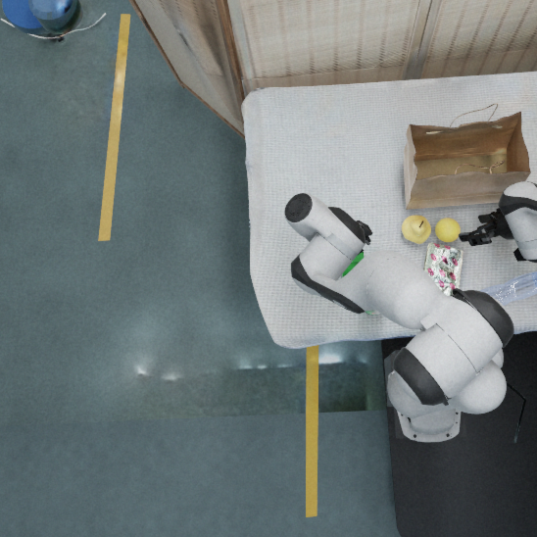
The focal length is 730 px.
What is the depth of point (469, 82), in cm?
209.4
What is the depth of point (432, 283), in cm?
122.6
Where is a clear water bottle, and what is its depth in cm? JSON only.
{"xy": [508, 291], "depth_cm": 184.9}
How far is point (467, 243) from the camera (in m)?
1.950
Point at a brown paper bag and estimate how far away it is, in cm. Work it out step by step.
Location: (444, 176)
Endpoints: (403, 160), (527, 150)
Apparent size = √((527 − 403)² + (160 − 150)²) = 124 px
Physical size ≈ 30.7 cm
Depth = focal length × physical size / apparent size = 730 × 30.7 / 124 = 180.7 cm
